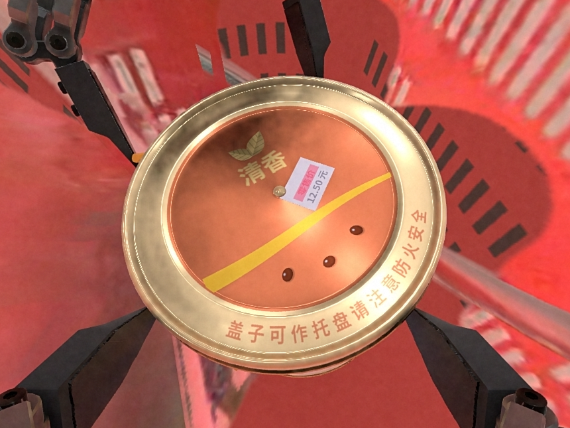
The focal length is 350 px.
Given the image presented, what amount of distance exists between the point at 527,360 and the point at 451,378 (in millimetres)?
174

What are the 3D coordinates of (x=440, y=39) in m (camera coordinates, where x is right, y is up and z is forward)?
(0.108, 0.121, 0.236)

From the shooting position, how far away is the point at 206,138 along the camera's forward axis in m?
0.165

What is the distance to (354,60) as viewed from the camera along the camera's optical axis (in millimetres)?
340

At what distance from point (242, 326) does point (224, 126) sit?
93 mm

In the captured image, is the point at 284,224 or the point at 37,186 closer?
the point at 284,224

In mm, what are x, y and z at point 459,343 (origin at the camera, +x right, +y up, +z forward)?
(50, -37, 101)

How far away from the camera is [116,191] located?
1.010 feet

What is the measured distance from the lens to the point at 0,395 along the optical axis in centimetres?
7.7

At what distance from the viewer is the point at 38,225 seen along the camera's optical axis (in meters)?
0.194

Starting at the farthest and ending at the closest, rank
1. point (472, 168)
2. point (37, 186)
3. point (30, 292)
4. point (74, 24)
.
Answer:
point (472, 168), point (37, 186), point (30, 292), point (74, 24)

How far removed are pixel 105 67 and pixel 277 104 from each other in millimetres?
192

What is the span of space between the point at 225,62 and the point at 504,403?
1.146 feet

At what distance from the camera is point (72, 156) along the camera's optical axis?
25.4 cm

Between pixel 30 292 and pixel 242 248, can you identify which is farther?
pixel 30 292

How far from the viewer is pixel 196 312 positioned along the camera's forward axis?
0.423ft

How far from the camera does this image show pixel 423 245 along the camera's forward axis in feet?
0.432

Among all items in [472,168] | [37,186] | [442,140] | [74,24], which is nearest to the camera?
[74,24]

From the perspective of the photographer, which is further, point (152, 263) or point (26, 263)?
point (26, 263)

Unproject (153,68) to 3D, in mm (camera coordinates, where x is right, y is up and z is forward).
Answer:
(-119, 132, 313)

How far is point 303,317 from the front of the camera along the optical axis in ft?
0.408

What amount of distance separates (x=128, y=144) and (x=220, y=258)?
69mm

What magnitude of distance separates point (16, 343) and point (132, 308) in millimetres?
110
